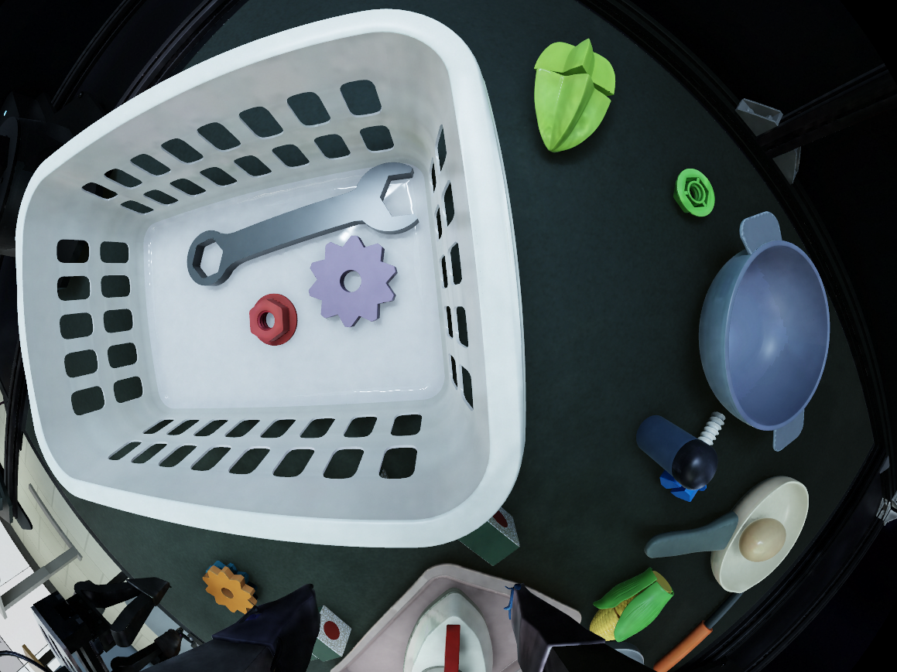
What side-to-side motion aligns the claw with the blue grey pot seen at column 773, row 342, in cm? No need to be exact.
27 centimetres right

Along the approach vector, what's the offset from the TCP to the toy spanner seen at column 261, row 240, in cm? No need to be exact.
Approx. 15 centimetres

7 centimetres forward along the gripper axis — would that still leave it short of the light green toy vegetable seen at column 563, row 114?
Yes

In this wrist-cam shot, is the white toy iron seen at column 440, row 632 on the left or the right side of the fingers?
Right

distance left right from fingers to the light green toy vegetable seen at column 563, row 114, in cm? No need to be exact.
8 centimetres right

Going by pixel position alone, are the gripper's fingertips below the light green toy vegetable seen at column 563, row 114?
Yes

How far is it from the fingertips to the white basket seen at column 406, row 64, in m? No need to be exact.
Approx. 0.18 metres

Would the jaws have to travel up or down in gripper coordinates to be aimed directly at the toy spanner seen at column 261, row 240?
Up

